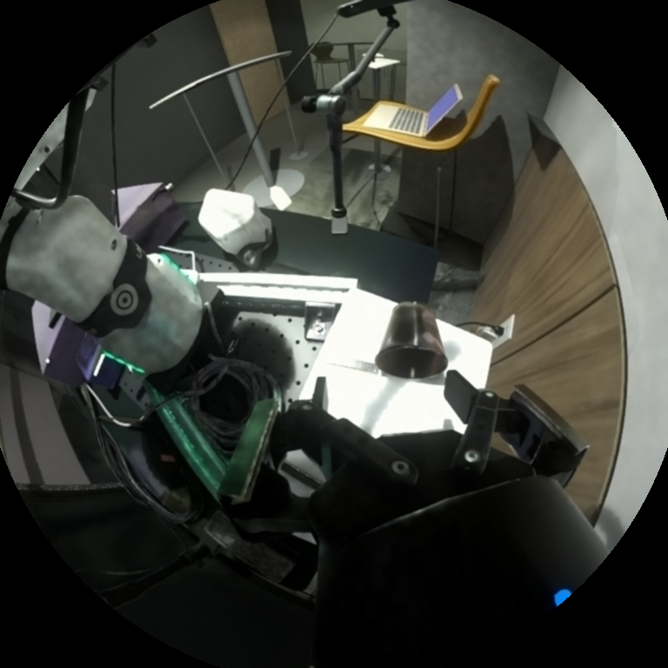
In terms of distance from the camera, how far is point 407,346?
0.652 ft

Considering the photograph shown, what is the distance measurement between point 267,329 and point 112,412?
37.3 cm

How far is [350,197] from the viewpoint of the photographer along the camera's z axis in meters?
1.488

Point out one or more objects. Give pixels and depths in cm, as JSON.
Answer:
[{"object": "dark cup", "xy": [405, 326], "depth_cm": 21.6}, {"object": "grey cable coil", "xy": [252, 370], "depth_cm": 30.3}, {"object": "chair", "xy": [449, 134], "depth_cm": 59.1}, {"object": "laptop", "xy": [407, 123], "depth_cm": 61.5}]

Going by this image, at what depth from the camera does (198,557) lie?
0.195m

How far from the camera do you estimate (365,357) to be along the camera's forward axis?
26.7 centimetres

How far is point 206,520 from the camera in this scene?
250 mm

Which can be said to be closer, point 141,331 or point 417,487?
point 417,487

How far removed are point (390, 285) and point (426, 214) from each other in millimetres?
1237

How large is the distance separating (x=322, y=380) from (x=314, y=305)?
0.557ft

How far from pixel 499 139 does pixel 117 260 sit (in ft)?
4.314

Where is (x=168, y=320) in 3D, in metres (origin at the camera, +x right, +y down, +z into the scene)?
(-0.196, -0.016, 0.242)

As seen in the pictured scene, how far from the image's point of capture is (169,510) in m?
0.253

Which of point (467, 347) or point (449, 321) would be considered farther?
point (449, 321)

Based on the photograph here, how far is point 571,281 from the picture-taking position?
0.310 metres

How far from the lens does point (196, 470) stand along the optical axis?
23.8cm

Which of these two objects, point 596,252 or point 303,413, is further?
point 596,252

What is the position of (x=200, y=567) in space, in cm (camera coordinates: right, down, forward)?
(-18.0, 31.5, 18.1)
